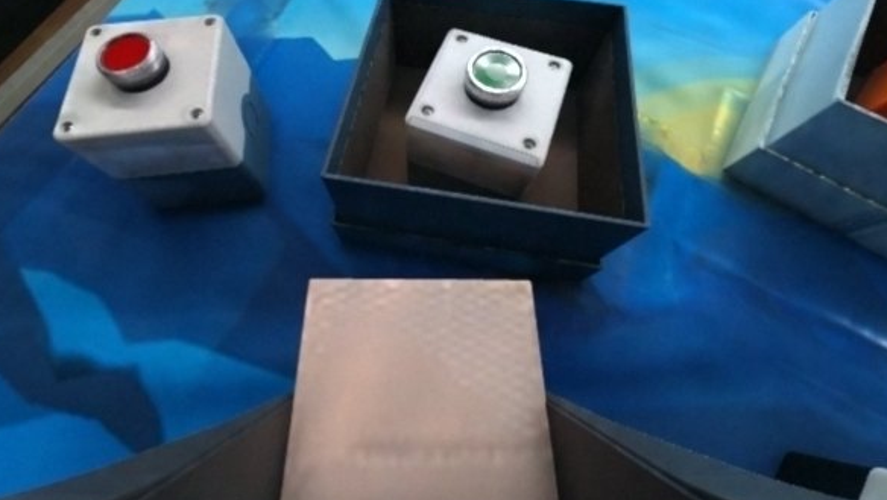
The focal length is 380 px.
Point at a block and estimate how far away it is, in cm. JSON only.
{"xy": [385, 499], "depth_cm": 7.8}
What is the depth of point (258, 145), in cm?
24.1
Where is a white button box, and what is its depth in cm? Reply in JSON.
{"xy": [467, 107], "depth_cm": 18.6}
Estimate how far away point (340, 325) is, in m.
0.093
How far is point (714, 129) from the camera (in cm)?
27.6
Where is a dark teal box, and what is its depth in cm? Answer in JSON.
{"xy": [419, 245], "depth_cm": 21.6}
